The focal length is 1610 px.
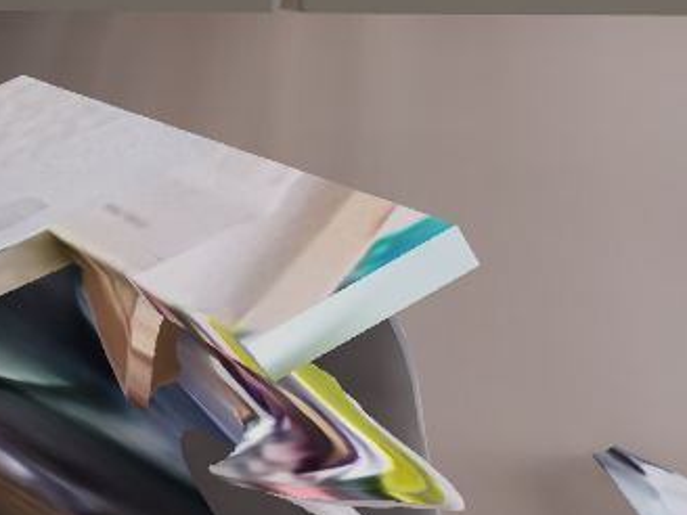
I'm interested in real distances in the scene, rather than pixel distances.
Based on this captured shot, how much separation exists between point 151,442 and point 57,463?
0.026m

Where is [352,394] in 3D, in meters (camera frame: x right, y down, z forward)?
(0.002, 0.035, 0.408)

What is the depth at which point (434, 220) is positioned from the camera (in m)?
0.337

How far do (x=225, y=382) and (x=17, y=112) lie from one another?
0.126m

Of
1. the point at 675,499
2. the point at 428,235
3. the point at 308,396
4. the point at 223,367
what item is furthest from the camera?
the point at 675,499

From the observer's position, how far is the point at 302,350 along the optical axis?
34.0 centimetres

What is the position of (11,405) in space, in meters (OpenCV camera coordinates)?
(-0.090, 0.040, 0.433)

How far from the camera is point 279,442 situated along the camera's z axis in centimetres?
37.7

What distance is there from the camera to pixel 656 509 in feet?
1.905

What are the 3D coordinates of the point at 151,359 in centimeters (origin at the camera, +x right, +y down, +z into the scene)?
(-4.6, 2.5, 38.8)

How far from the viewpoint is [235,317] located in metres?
0.345

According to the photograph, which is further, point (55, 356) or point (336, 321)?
point (55, 356)

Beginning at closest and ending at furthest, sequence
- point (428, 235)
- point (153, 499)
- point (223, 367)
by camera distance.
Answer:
point (428, 235)
point (223, 367)
point (153, 499)

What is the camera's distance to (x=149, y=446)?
44.1 cm

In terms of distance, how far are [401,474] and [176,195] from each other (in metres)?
0.089

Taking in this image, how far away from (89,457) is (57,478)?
0.010 m

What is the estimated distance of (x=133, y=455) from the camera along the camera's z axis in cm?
43.9

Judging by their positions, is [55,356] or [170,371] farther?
[55,356]

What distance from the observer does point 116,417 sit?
1.440ft

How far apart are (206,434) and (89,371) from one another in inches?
1.42

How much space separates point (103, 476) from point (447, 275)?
14.1 cm

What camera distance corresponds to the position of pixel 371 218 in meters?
0.348

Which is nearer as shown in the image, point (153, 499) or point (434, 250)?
point (434, 250)
